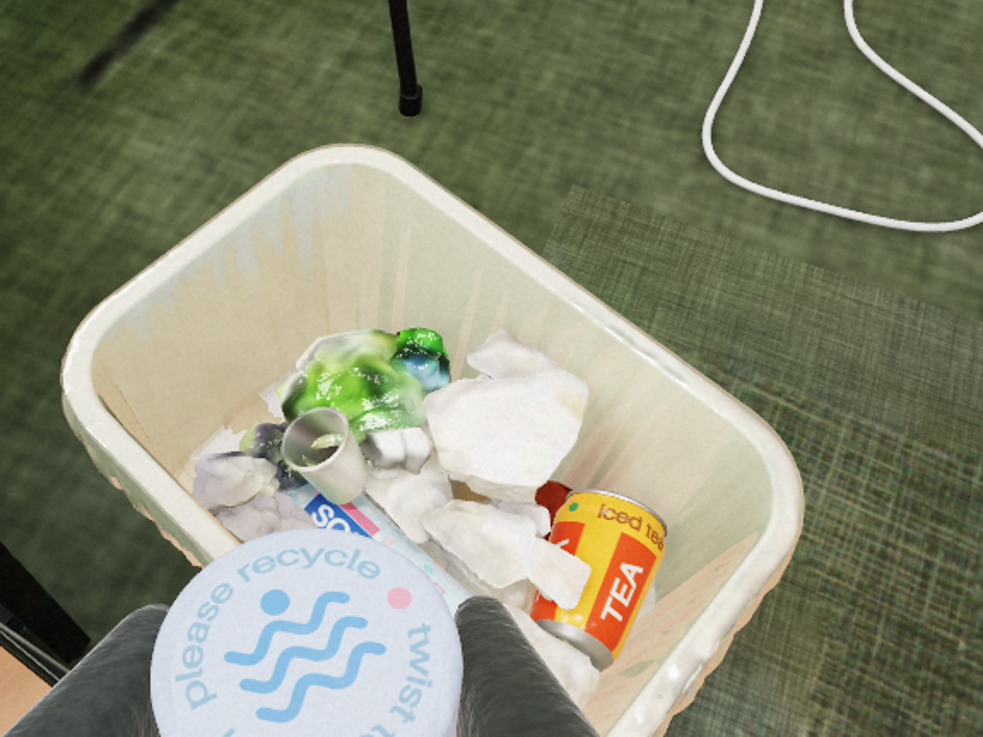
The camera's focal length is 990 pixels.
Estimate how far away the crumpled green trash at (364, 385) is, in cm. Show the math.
Physical size ~ 11.2 cm
Edges: (292, 468), (415, 328)
Apparent size = sqrt((415 - 292)**2 + (468 - 328)**2) = 186 px
Depth = focal length * physical size / apparent size = 990 * 11.2 / 186 = 59.6 cm
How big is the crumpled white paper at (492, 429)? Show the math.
Physical size ~ 8.8 cm
Edges: (455, 480), (546, 359)
Apparent size = sqrt((546 - 455)**2 + (480 - 359)**2) = 151 px
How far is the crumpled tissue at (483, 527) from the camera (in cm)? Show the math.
Physical size ~ 14.5 cm
Edges: (364, 440), (579, 597)
Apparent size = sqrt((579 - 364)**2 + (597 - 440)**2) = 266 px
Depth = focal length * physical size / apparent size = 990 * 14.5 / 266 = 54.0 cm
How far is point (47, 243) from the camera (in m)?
0.992
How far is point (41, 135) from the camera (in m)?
1.069
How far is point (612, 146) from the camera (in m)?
1.062
